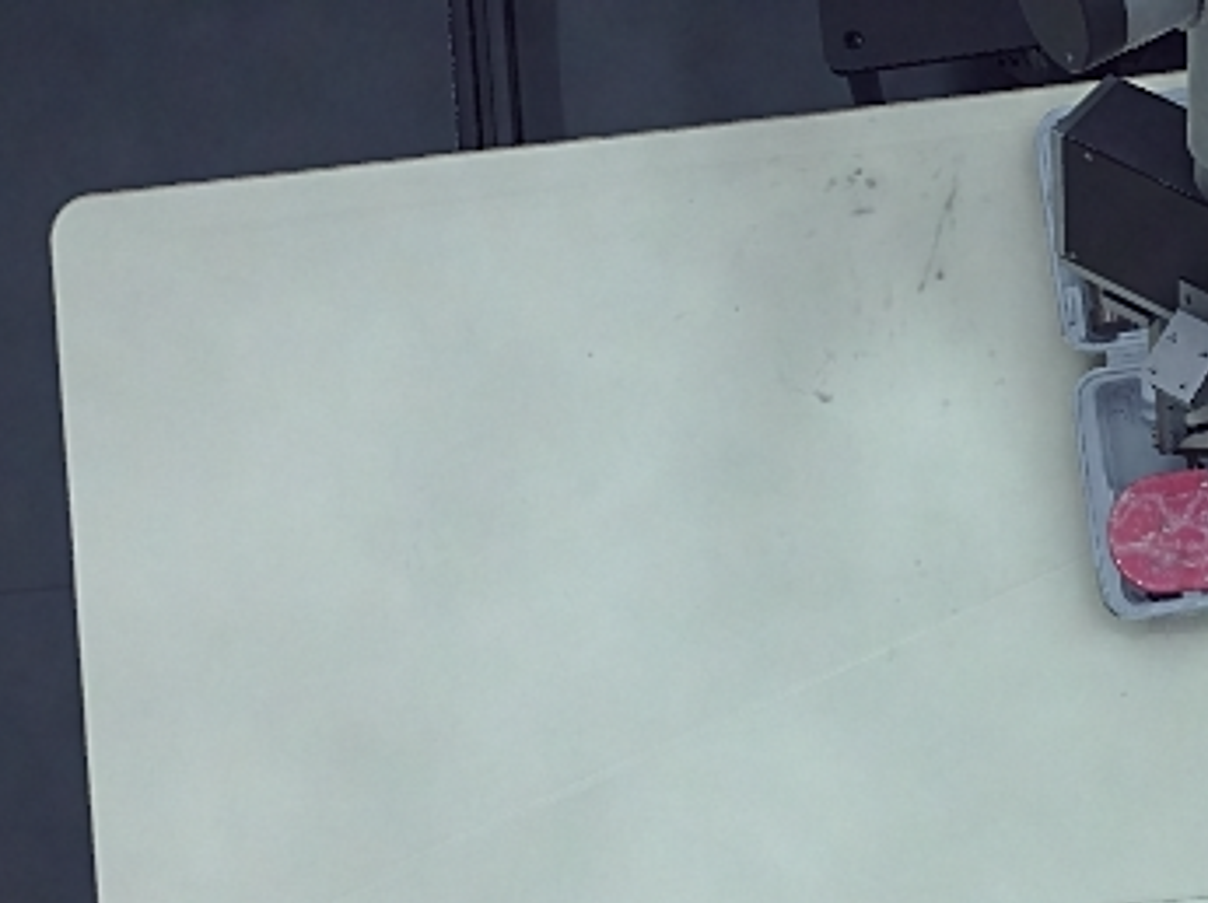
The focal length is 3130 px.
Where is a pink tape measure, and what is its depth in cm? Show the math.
Position in the image: (1160, 509)
Opposite edges: (1159, 472), (1179, 596)
Size in the image = √((1179 - 1159)² + (596 - 472)²) = 126 px
Real size ≈ 5.9 cm
Depth = focal length · real size / size in the image = 3130 · 5.9 / 126 = 146.6 cm
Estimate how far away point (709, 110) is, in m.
2.27
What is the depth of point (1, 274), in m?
2.29
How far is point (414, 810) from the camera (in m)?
1.48
